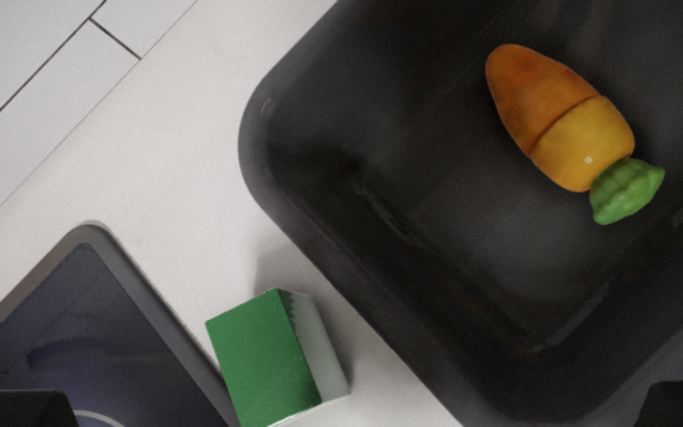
the green block @ (266, 358) distance from lens: 19 cm.
camera range to the surface at (285, 321): 19 cm.
the green block @ (266, 358) → the surface at (542, 261) length: 14 cm.
range the surface at (317, 229) to the surface at (140, 391): 9 cm.
the surface at (135, 361) camera range: 23 cm.
depth reading for the surface at (542, 261): 26 cm.
depth of the surface at (403, 226): 28 cm.
